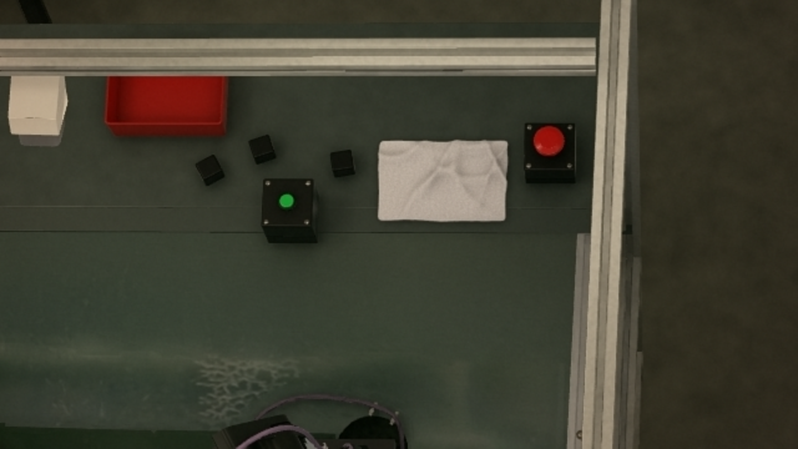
Input: How wide is the red push button at 551,161, so I know how far to open the claw? Reply in plain English.
Output: The width of the red push button at 551,161 is 0.07 m.
Input: I'd like the distance from the camera to the red push button at 551,161. Reply in plain English.
Output: In camera coordinates, the red push button at 551,161 has a depth of 3.98 m.
Input: The rag at 408,192 — how wide is it in reality? Reply in plain English.
Output: For the rag at 408,192, the width is 0.11 m.
